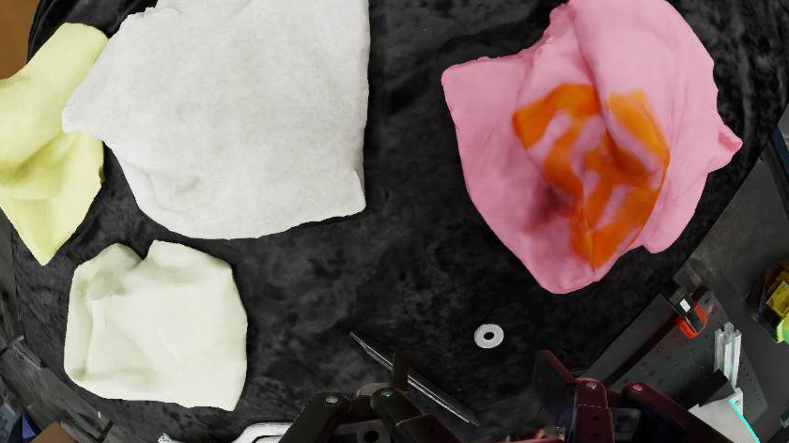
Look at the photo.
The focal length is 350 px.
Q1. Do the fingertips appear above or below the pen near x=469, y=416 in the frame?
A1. In the frame, the fingertips are above the pen near x=469, y=416.

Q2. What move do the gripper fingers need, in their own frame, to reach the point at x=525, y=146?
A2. 26mm right, 106mm up and 8mm forward.

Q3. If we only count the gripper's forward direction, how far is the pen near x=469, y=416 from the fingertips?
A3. Roughly 93mm.

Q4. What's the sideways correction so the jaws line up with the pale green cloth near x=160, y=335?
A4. I'd say 210mm left.

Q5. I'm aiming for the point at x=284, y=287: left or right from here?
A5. Left for the point at x=284, y=287.

